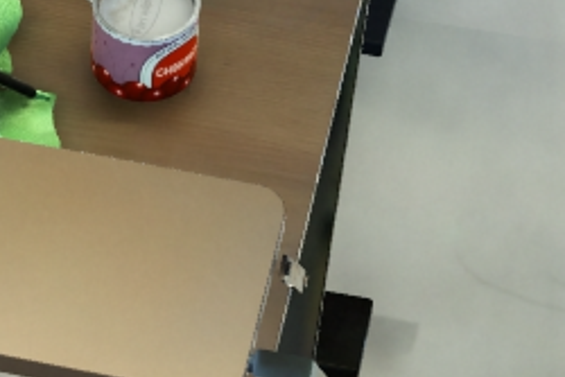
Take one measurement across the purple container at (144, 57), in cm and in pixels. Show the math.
Real size ≈ 6.4 cm
Opposite edges: (90, 55), (196, 60)
Size in the image = √((196 − 90)² + (60 − 55)²) = 106 px
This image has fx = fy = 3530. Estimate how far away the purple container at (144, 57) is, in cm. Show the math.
Distance = focal length × real size / size in the image = 3530 × 6.4 / 106 = 213.1 cm
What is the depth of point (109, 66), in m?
2.137
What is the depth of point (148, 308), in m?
1.880
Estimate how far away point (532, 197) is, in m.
3.030
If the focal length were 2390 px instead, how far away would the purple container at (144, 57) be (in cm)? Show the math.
Distance = focal length × real size / size in the image = 2390 × 6.4 / 106 = 144.3 cm
